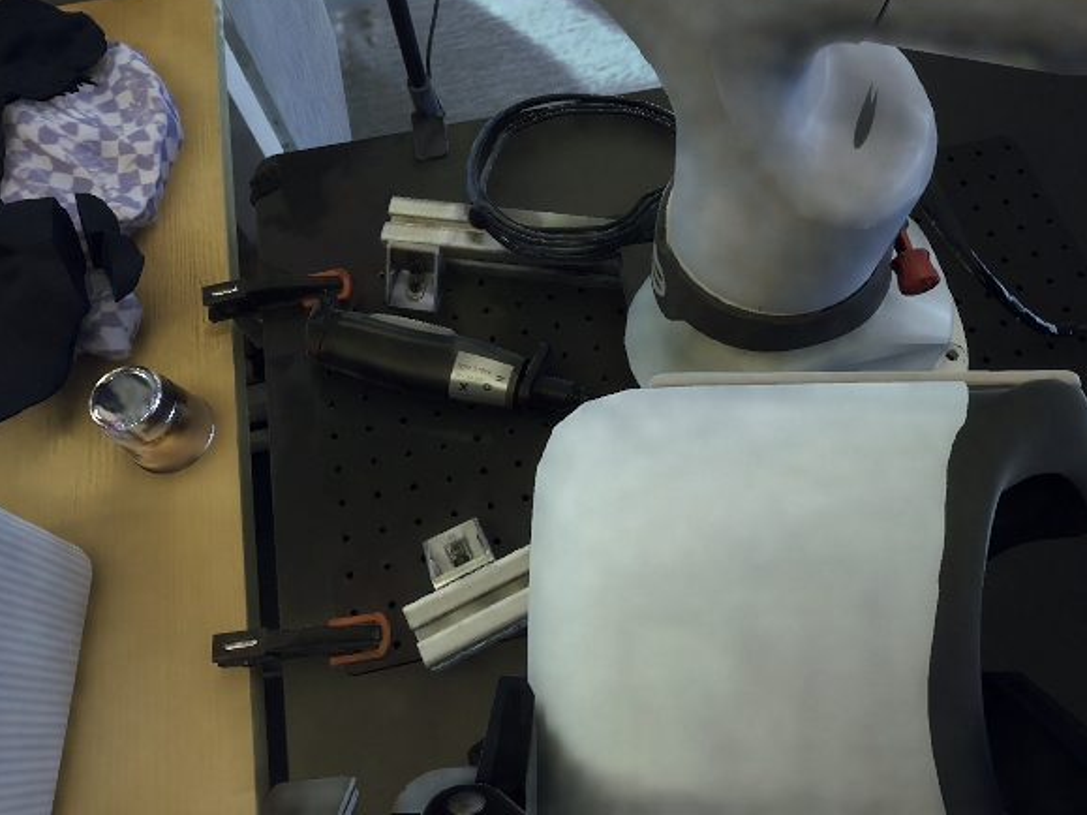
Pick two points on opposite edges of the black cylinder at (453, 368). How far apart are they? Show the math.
Real size ~ 4.7 cm
Opposite edges: (446, 399), (461, 336)
Size in the image = sqrt((461 - 446)**2 + (399 - 336)**2) = 65 px
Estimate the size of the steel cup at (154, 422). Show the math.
Real size ~ 8.7 cm
Opposite edges: (94, 388), (205, 452)
Size in the image = sqrt((205 - 94)**2 + (452 - 388)**2) = 128 px
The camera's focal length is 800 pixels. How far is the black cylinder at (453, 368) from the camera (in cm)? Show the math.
Depth = focal length * real size / size in the image = 800 * 4.7 / 65 = 57.8 cm
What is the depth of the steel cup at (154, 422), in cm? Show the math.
Depth = focal length * real size / size in the image = 800 * 8.7 / 128 = 54.4 cm
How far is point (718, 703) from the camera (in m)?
0.126
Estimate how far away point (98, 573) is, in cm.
55.7
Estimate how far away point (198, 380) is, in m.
0.617
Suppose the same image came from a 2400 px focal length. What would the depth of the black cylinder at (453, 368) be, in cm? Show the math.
Depth = focal length * real size / size in the image = 2400 * 4.7 / 65 = 173.5 cm
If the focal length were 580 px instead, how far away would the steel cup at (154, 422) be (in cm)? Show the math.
Depth = focal length * real size / size in the image = 580 * 8.7 / 128 = 39.4 cm
